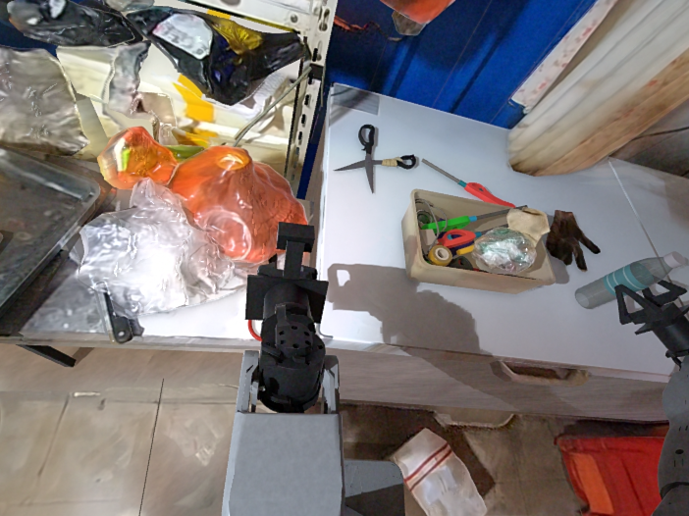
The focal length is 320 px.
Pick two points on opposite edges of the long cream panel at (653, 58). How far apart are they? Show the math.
Real span: about 26.8 cm
Edges: (616, 5), (684, 102)
Span in pixels = sqrt((684 - 616)^2 + (102 - 5)^2) = 118 px
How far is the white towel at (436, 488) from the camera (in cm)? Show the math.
Real span: about 21.0 cm
Edges: (417, 501), (467, 469)
Span in pixels = sqrt((467 - 417)^2 + (501 - 469)^2) = 59 px
Distance from the camera = focal length * real span / span in pixels = 320 * 21.0 / 59 = 113.9 cm
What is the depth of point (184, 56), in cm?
57.4
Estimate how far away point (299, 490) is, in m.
0.24
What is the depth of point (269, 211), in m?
0.64
